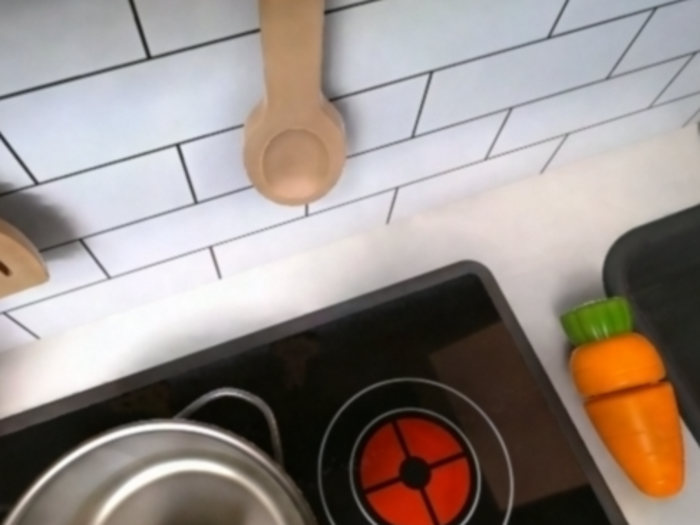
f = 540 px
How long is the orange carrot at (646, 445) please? 49 millimetres
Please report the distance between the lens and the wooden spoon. 162 millimetres
